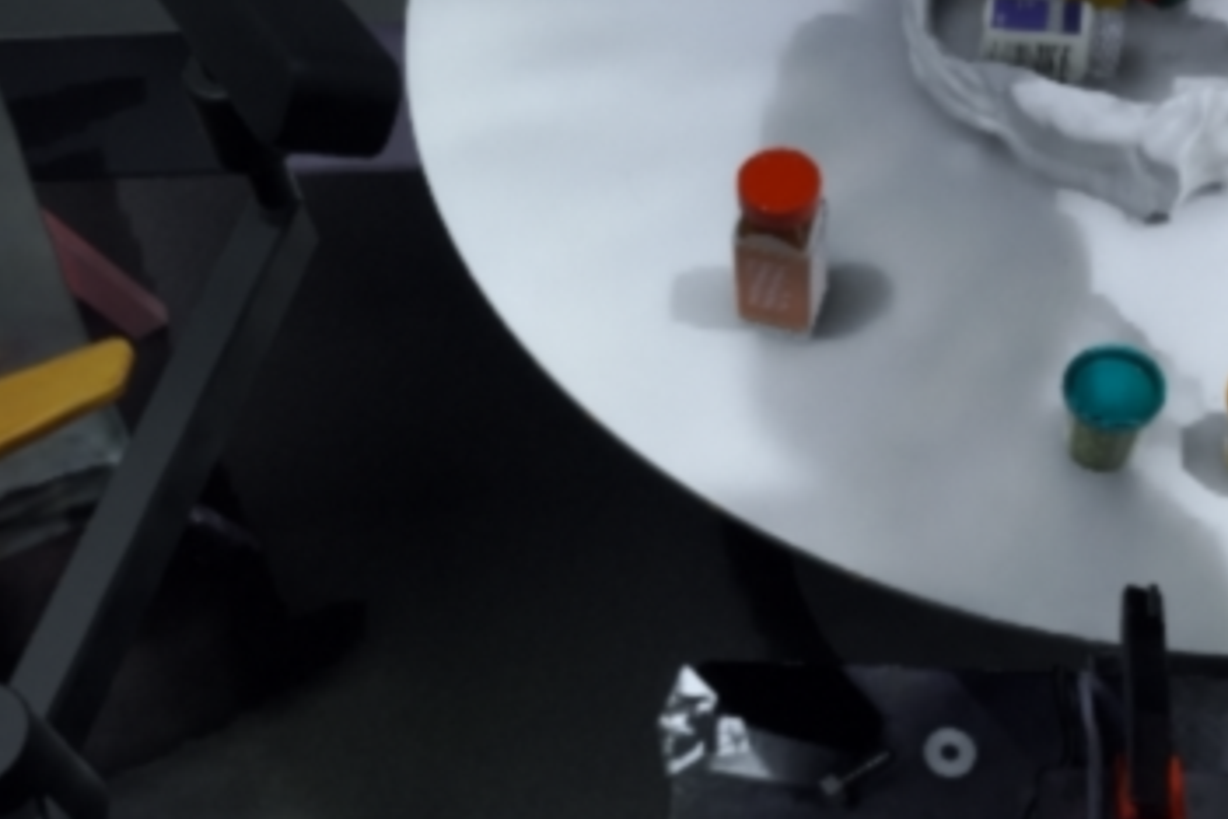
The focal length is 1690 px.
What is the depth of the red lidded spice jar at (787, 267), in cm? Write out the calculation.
Actual span ≈ 5.0 cm
Endpoints: (734, 267), (824, 267)
Apparent span = 824 - 734 = 90 px
Depth = focal length · actual span / apparent span = 1690 · 5.0 / 90 = 93.9 cm
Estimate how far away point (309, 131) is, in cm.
43.3
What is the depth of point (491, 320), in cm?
190.5
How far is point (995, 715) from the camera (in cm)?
71.3
